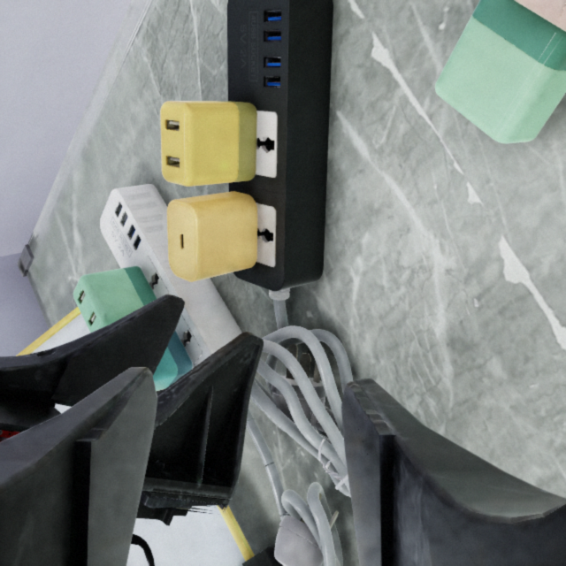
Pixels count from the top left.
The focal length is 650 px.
Projected onto the approach axis, the distance from the fingertips to the yellow-orange plug seen at (226, 236) comes to 166 millimeters.
From the lens, the yellow plug seen at (215, 156) is about 328 millimeters away.
The point at (118, 346) has a depth from the camera of 366 millimeters.
